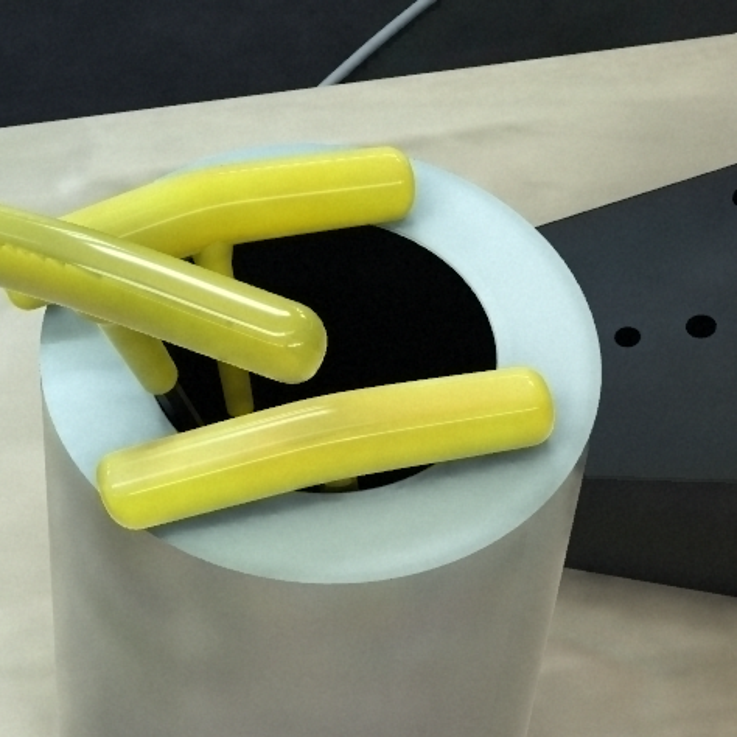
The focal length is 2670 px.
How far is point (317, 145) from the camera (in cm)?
51.1
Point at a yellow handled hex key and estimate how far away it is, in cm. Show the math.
Position in the image: (524, 412)
Opposite edges: (99, 491), (551, 401)
Size in pixels = √((551 - 99)² + (491 - 401)²) = 461 px
Actual size ≈ 7.9 cm
Distance = focal length × actual size / size in pixels = 2670 × 7.9 / 461 = 45.8 cm
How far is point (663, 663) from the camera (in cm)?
62.4
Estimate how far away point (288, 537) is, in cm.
45.4
